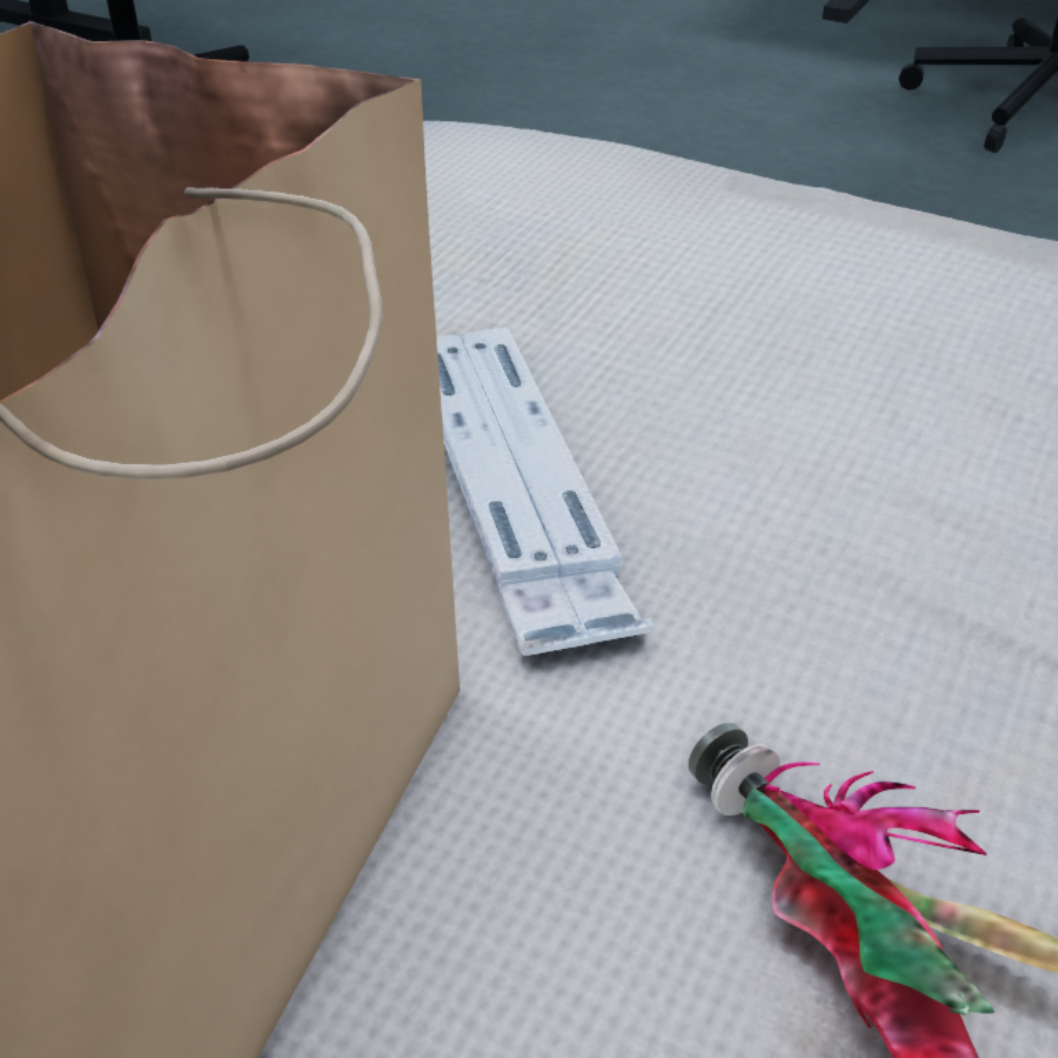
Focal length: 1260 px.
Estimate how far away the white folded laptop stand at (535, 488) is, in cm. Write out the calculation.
Physical size ≈ 6.4 cm
Endpoints: (472, 518), (578, 468)
Size in pixels = sqrt((578 - 472)^2 + (518 - 468)^2) = 117 px
Distance = focal length * physical size / size in pixels = 1260 * 6.4 / 117 = 68.9 cm
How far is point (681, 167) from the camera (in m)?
0.985
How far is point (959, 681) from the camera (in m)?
0.573
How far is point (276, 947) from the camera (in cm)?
43.2
